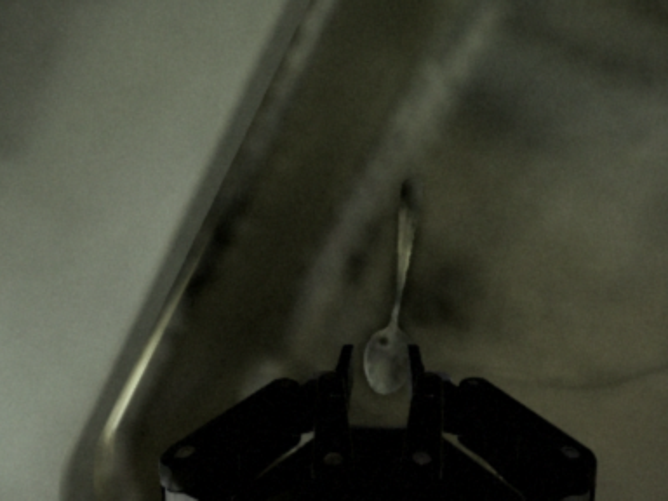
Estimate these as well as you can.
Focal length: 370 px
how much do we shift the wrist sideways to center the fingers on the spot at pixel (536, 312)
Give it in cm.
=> 10.7 right
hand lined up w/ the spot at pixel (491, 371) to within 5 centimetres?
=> no
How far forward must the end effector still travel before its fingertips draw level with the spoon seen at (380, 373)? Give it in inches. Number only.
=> 2.2
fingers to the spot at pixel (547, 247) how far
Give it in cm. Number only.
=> 13.5
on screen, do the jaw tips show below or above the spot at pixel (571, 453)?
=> above
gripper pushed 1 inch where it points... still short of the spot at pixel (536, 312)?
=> yes
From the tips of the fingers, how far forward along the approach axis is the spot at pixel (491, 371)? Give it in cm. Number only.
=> 4.8
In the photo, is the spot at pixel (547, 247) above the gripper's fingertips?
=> yes
